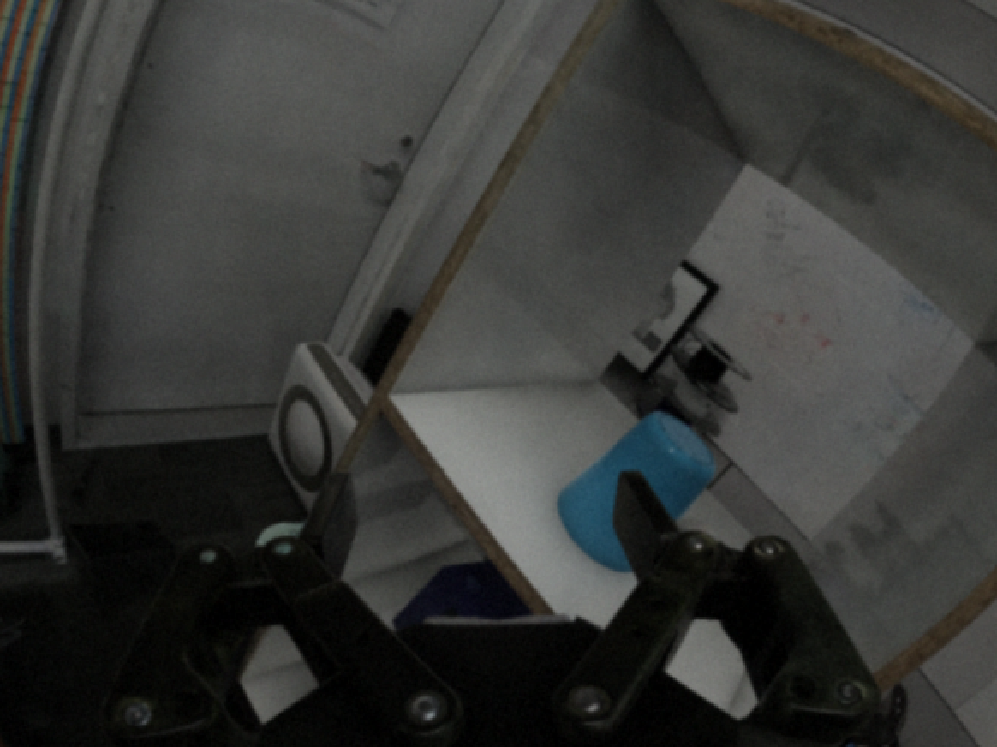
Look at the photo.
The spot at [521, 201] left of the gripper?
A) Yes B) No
B
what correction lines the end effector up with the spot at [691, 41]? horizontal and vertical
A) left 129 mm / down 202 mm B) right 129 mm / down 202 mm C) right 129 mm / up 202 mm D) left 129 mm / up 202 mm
C
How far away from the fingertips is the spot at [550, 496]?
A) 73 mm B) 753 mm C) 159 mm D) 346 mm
C
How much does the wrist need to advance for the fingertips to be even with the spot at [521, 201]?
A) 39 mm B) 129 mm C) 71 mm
B
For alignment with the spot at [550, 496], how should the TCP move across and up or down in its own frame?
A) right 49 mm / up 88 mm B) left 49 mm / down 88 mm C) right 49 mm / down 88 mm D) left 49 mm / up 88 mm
C
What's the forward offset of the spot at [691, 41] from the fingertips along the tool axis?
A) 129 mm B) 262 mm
A
